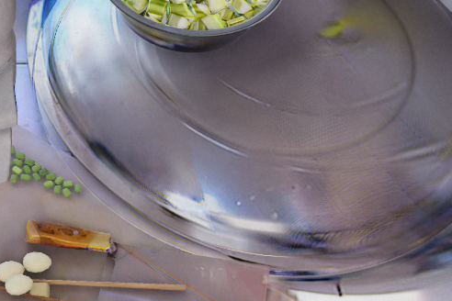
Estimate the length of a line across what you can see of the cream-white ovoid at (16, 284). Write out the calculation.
Actual size ≈ 3.1 cm
Endpoints: (5, 284), (32, 284)
Apparent size = 32 - 5 = 27 px
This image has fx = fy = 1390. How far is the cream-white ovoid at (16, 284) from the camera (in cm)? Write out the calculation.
Depth = focal length * actual size / apparent size = 1390 * 3.1 / 27 = 159.6 cm
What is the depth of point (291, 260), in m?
1.626
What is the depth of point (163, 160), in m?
1.643
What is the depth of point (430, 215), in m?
1.685
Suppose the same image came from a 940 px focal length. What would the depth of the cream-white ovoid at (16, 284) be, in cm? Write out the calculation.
Depth = focal length * actual size / apparent size = 940 * 3.1 / 27 = 107.9 cm
